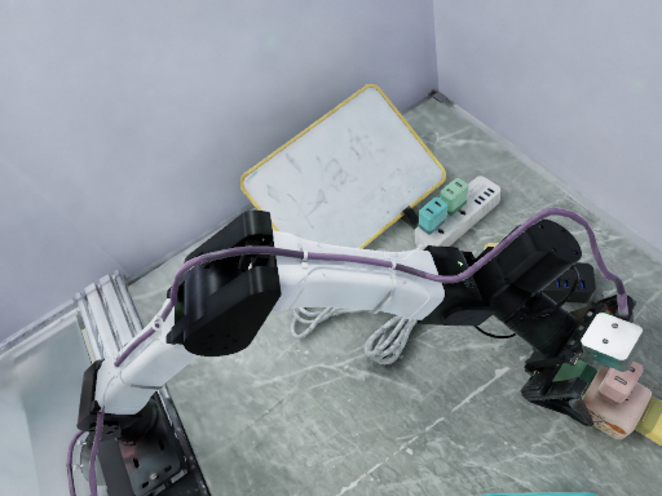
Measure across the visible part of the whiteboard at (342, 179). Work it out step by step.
Physical span ≈ 21.1 cm
Endpoints: (306, 129), (381, 232)
Span in pixels = √((381 − 306)² + (232 − 129)²) = 127 px
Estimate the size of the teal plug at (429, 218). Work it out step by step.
Physical span ≈ 5.7 cm
Endpoints: (420, 228), (446, 202)
Span in pixels = √((446 − 420)² + (228 − 202)²) = 37 px
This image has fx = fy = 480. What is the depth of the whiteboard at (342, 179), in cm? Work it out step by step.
Distance from the camera = focal length × physical span / span in pixels = 480 × 21.1 / 127 = 79.7 cm
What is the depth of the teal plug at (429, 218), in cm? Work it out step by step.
Distance from the camera = focal length × physical span / span in pixels = 480 × 5.7 / 37 = 73.9 cm
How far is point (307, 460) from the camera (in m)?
0.650
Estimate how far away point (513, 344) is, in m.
0.676
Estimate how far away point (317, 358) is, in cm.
72.6
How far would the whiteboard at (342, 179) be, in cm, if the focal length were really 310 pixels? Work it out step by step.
Distance from the camera = focal length × physical span / span in pixels = 310 × 21.1 / 127 = 51.5 cm
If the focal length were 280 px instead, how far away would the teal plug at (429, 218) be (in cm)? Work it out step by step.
Distance from the camera = focal length × physical span / span in pixels = 280 × 5.7 / 37 = 43.1 cm
